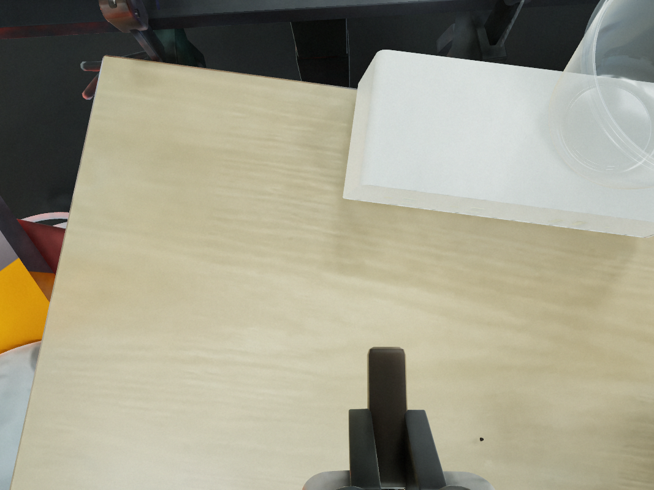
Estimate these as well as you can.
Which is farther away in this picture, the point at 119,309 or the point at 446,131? It would be the point at 119,309.
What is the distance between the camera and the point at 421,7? Roughly 32.0 centimeters.
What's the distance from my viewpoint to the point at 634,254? I'd say 27.6 centimeters.
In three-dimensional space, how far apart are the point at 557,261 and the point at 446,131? Roughly 11.7 centimeters.
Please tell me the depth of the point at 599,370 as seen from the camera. About 27.0 centimeters.
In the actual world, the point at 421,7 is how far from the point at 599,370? That's roughly 27.1 centimeters.
